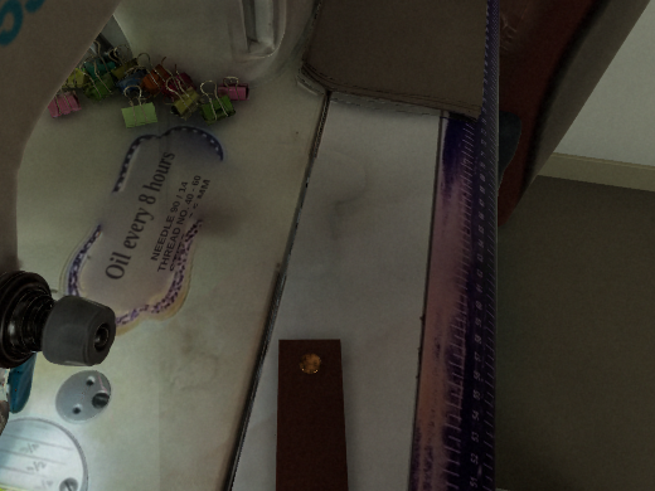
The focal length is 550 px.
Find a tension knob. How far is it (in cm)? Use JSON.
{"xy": [66, 327], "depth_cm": 13.1}
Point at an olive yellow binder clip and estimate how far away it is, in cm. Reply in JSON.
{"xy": [189, 97], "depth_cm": 34.6}
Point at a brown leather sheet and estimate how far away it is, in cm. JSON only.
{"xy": [404, 97], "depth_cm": 35.2}
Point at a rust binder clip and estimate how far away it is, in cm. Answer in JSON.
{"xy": [154, 87], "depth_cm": 34.9}
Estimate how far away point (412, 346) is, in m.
0.267
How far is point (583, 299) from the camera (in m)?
1.123
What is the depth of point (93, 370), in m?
0.258
